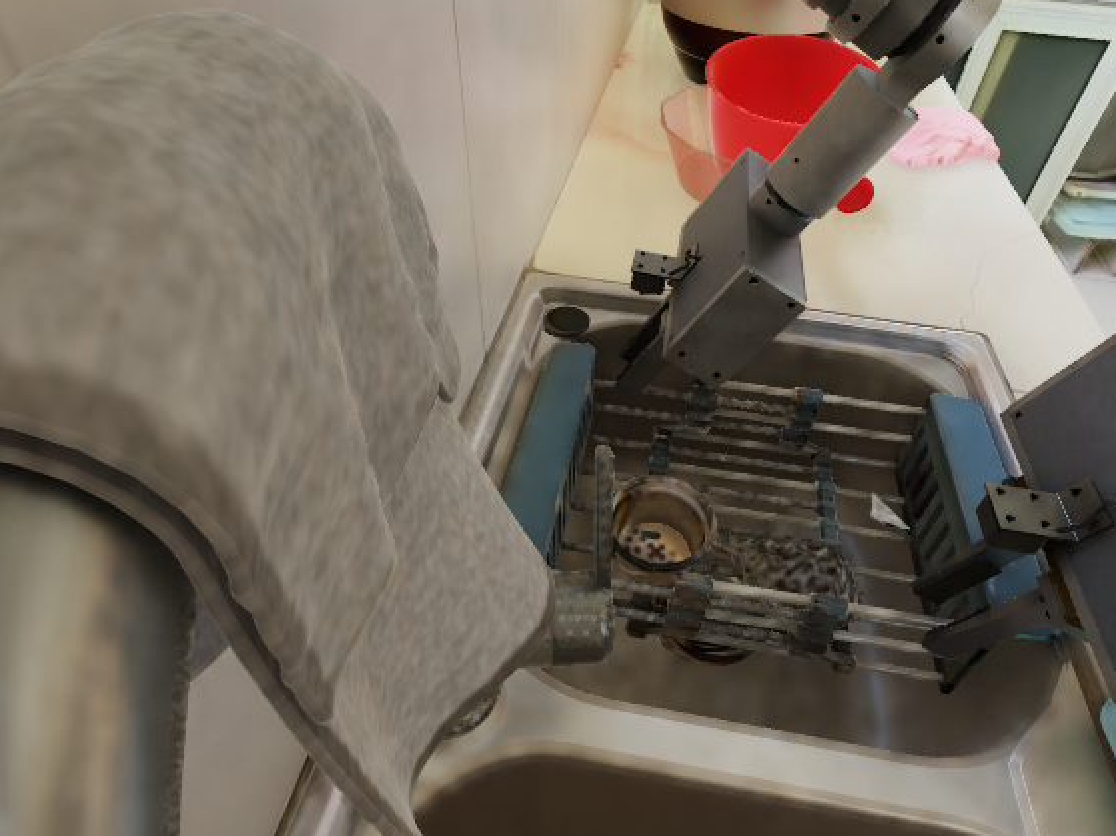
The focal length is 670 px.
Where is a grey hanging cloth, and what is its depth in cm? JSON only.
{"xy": [220, 364], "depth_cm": 5.4}
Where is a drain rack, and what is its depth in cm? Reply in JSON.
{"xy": [947, 433], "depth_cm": 48.8}
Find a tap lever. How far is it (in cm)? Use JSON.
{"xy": [585, 589], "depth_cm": 30.4}
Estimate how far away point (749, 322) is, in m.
0.39
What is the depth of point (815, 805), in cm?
31.9
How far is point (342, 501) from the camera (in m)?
0.07
